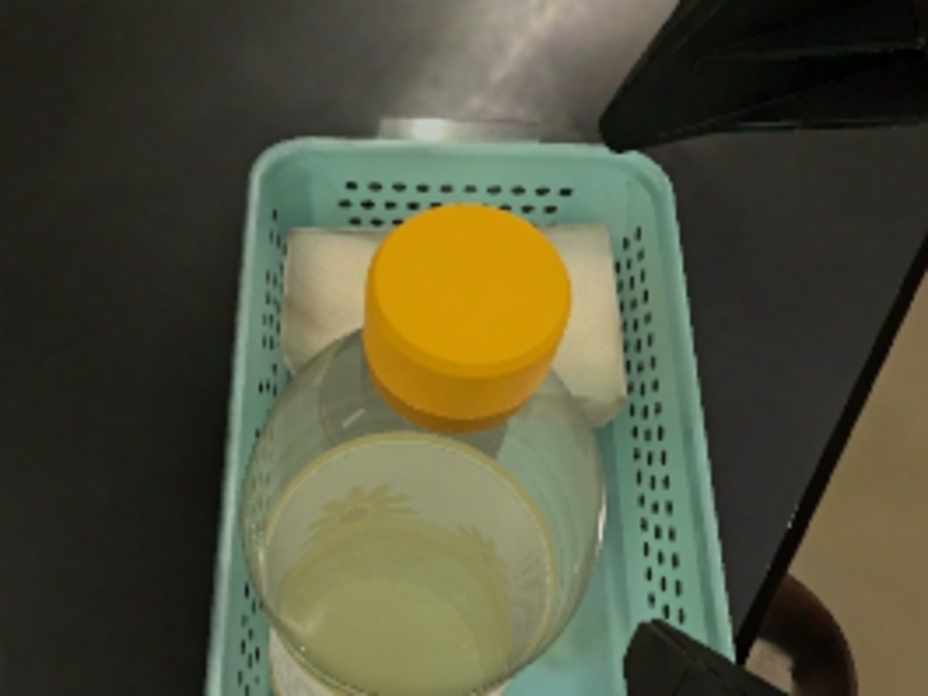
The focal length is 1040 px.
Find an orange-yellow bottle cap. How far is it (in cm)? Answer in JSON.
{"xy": [464, 292], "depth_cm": 16.2}
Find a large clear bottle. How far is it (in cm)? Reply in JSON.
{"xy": [390, 536], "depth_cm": 19.9}
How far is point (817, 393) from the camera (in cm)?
46.1
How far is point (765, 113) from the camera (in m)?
0.254
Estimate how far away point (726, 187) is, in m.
0.510
